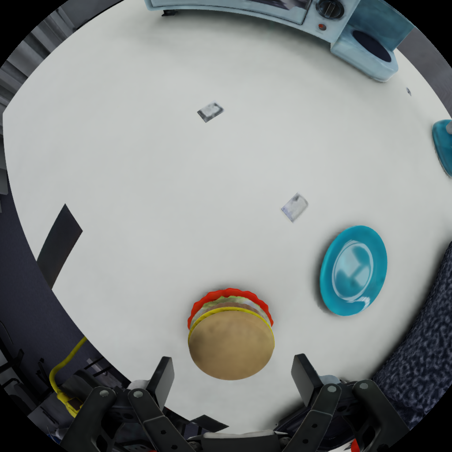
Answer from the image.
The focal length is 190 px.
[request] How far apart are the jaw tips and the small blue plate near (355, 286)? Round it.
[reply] about 15 cm
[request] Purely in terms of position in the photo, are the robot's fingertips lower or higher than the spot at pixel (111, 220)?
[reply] lower
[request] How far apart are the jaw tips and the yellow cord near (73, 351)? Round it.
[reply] about 41 cm
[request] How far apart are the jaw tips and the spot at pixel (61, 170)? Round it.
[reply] about 29 cm
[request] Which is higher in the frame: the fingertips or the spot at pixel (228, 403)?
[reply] the fingertips
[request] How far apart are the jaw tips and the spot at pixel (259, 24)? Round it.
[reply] about 44 cm
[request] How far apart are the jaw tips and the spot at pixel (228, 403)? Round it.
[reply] about 14 cm
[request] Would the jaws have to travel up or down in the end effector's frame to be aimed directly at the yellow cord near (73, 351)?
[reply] down
